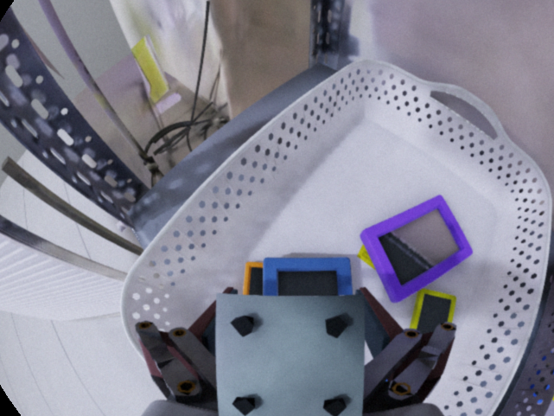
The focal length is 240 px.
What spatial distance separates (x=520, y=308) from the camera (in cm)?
11.1

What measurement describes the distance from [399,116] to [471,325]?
24.0 cm

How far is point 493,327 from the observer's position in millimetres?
127

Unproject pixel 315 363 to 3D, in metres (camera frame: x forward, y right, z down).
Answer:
(0.036, 0.006, 0.028)

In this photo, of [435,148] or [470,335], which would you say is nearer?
[470,335]

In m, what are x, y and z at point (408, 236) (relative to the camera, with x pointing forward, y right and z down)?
(0.194, 0.118, 0.026)

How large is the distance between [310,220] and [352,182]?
60mm

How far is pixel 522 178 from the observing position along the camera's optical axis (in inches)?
6.34

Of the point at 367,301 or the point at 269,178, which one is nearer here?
the point at 367,301

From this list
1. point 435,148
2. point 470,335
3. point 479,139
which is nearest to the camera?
point 470,335

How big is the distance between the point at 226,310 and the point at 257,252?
0.173m

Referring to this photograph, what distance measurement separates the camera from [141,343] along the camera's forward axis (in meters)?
0.085

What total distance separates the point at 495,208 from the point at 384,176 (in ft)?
0.504

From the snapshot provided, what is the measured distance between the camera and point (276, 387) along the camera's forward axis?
3.5 cm

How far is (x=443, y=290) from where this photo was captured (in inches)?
7.00

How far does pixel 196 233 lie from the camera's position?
177mm

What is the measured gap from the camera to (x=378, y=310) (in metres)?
0.113
